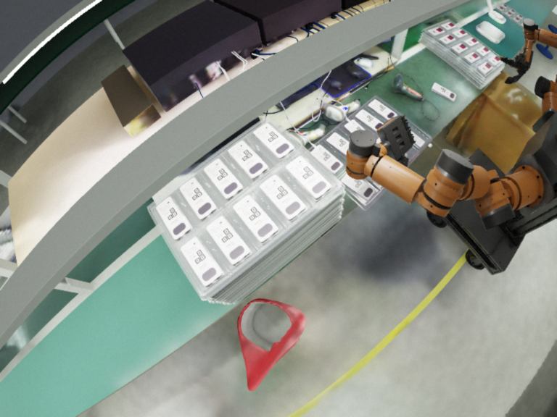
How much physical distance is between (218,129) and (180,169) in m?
0.079

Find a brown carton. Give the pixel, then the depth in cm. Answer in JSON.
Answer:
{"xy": [126, 87], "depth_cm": 76.0}

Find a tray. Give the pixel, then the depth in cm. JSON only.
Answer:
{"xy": [226, 277], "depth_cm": 70.1}

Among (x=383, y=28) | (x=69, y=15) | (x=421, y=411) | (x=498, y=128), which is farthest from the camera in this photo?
(x=498, y=128)

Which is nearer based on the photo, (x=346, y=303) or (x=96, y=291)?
(x=96, y=291)

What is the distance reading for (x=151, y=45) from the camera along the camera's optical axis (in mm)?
749

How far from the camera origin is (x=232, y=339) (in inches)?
63.05

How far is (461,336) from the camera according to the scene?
1.417 meters

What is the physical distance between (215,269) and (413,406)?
1.603 m

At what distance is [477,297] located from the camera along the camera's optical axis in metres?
1.489

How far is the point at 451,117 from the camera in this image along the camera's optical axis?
3.817ft

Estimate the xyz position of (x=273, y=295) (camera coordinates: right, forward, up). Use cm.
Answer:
(-2.9, 168.0, -54.2)

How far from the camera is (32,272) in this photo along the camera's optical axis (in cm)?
32.9

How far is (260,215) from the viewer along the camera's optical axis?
2.492 feet

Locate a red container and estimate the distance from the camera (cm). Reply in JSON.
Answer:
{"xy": [266, 361], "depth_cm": 123.4}

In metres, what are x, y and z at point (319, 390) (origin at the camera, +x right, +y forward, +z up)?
(0.249, 1.427, -1.109)

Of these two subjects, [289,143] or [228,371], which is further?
[228,371]

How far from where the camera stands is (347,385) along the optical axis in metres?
1.418

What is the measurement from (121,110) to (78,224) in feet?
1.716

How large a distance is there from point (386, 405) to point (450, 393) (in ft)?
1.487
